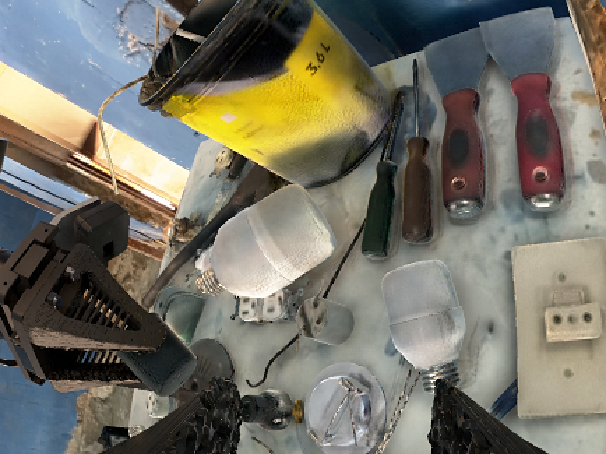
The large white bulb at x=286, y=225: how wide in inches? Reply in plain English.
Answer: To grasp the large white bulb at x=286, y=225, the gripper must open about 2.9 inches.
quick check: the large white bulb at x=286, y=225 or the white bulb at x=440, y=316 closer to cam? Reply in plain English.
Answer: In the comparison between the large white bulb at x=286, y=225 and the white bulb at x=440, y=316, the closer to the camera is the white bulb.
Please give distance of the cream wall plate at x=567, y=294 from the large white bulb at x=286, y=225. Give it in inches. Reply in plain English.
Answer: A string stretched from the cream wall plate at x=567, y=294 to the large white bulb at x=286, y=225 would measure 8.2 inches.
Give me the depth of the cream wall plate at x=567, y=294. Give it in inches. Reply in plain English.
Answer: The distance from the camera to the cream wall plate at x=567, y=294 is 7.7 inches.
